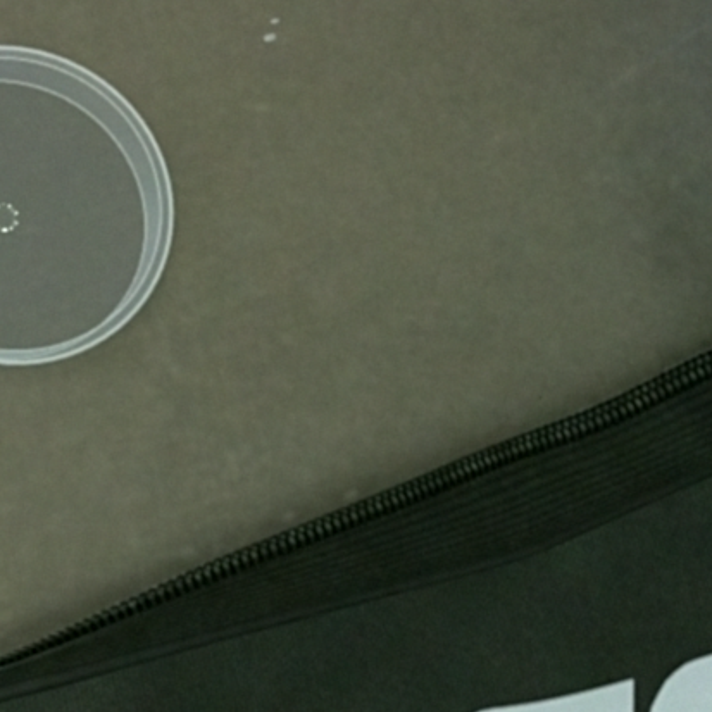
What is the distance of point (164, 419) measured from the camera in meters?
0.401

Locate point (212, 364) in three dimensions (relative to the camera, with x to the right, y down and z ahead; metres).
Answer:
(-0.029, 0.002, 0.407)

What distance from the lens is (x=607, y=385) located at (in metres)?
0.433

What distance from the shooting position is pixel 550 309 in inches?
17.06

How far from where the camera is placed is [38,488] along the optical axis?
390mm

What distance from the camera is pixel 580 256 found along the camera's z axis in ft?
1.438

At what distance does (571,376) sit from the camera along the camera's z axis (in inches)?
16.97

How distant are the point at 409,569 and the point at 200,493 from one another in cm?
4.5

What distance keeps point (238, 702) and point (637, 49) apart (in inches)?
7.04

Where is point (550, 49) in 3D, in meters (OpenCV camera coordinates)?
(0.043, -0.068, 0.448)

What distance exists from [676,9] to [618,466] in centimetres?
11.2

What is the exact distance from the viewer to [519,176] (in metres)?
0.438

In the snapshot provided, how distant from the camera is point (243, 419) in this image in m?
0.406

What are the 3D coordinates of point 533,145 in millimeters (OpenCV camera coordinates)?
(39, -46, 441)

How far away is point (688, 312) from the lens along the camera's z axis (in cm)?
44.3
